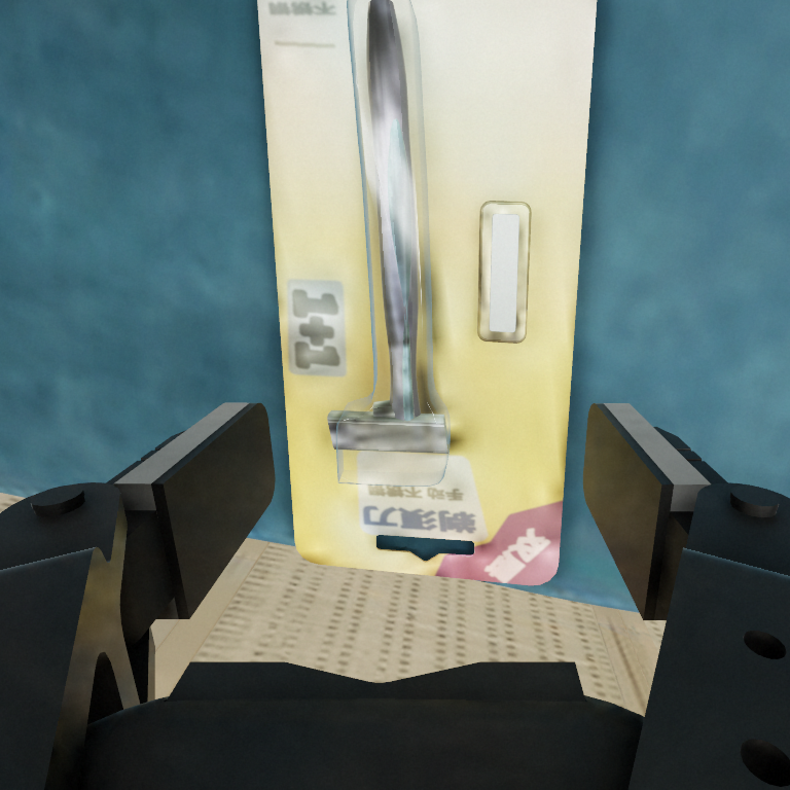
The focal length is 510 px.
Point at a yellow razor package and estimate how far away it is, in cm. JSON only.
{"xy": [452, 128], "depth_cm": 14.8}
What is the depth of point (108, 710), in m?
0.04
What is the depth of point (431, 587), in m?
0.65
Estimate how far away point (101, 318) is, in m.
0.17
